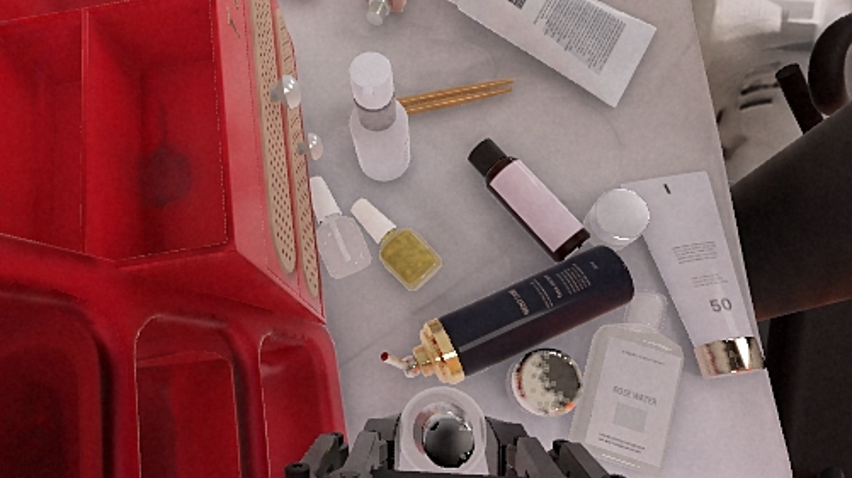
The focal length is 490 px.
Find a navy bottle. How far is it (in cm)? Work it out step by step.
Pixel: (558, 284)
Edge pixels: (454, 347), (627, 268)
Span in pixels = √((627 − 454)² + (347 − 268)²) = 190 px
Actual span ≈ 11.6 cm
Distance from the camera = focal length × actual span / span in pixels = 490 × 11.6 / 190 = 29.9 cm
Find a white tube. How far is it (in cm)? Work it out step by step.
Pixel: (698, 228)
Edge pixels: (663, 177), (710, 343)
Span in pixels = √((710 − 663)² + (343 − 177)²) = 173 px
Actual span ≈ 12.2 cm
Distance from the camera = focal length × actual span / span in pixels = 490 × 12.2 / 173 = 34.6 cm
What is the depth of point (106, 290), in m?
0.159
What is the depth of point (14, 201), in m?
0.190
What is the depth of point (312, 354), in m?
0.298
